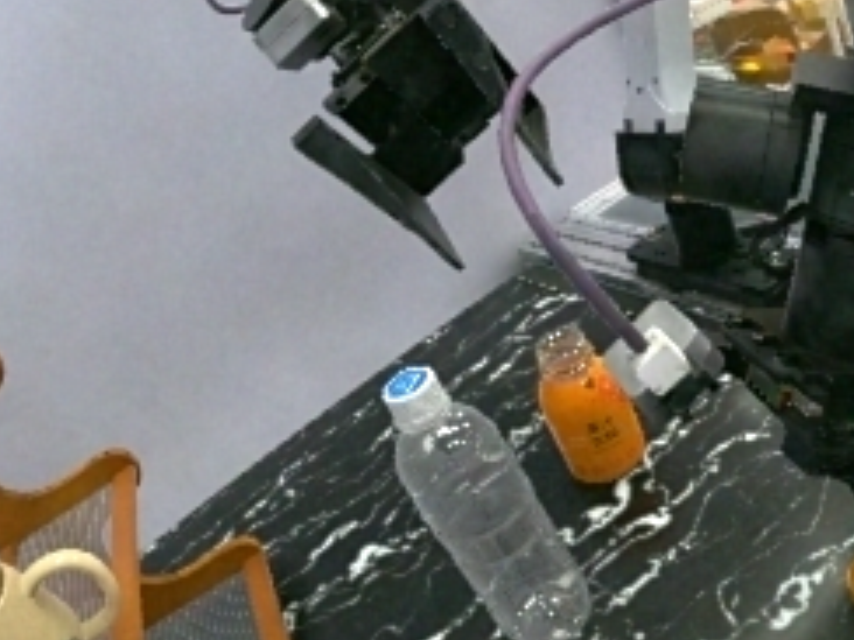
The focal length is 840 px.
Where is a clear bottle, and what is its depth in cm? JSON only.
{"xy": [442, 480], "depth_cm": 44.3}
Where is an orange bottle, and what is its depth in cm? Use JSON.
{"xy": [593, 414], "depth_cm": 60.5}
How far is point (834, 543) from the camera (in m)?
0.52
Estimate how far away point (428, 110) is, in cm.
49.3
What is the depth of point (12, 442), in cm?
75.3
